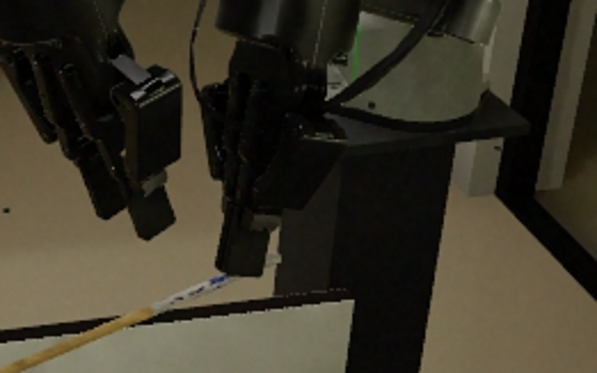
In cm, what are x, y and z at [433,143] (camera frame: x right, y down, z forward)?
(13.2, -4.3, 134.0)

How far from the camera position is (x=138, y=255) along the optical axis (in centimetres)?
266.8

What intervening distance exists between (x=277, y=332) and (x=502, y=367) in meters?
1.356

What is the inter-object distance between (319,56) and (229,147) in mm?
75

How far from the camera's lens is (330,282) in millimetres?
1446

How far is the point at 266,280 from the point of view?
2.635m

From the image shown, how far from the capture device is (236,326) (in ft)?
3.806

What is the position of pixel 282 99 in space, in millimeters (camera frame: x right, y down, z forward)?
(-8, -44, 688)

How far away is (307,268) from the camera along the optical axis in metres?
1.492

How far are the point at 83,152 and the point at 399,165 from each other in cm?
73.4

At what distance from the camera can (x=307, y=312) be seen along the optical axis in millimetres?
1180

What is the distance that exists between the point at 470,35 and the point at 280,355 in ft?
1.822

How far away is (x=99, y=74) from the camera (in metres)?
0.632

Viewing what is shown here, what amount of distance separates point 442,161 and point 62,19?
853 mm

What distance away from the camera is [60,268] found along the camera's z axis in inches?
102.31

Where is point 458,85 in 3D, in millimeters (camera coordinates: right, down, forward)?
(157, -99, 1339)

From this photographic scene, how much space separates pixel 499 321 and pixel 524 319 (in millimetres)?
51

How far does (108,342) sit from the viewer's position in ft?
3.680
